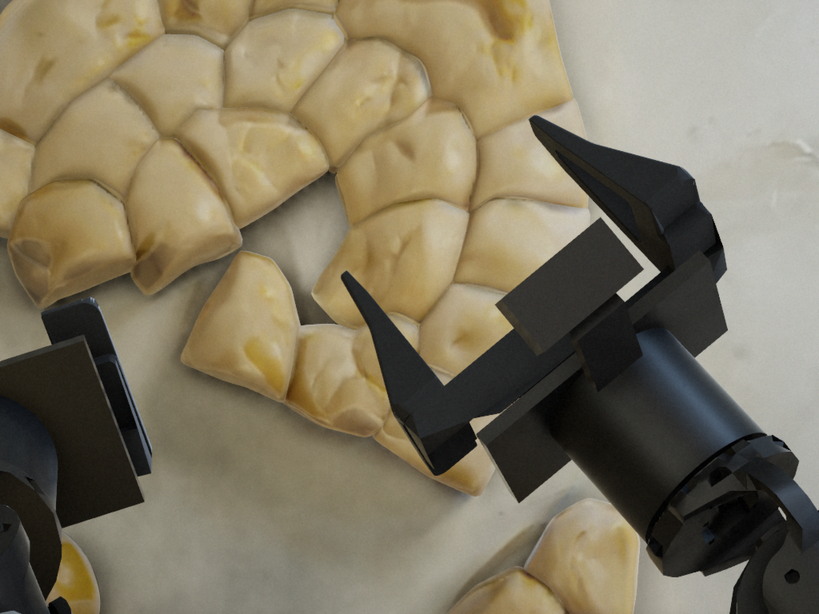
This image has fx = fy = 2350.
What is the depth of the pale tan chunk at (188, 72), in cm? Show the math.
Physical size ≈ 4.0 cm
Edges: (142, 109), (220, 48)
Size in pixels = √((220 − 142)² + (109 − 48)²) = 99 px
Distance from the camera = focal length × physical size / size in pixels = 2350 × 4.0 / 99 = 94.9 cm
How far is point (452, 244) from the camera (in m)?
0.95
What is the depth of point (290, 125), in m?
0.95
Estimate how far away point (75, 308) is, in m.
0.83
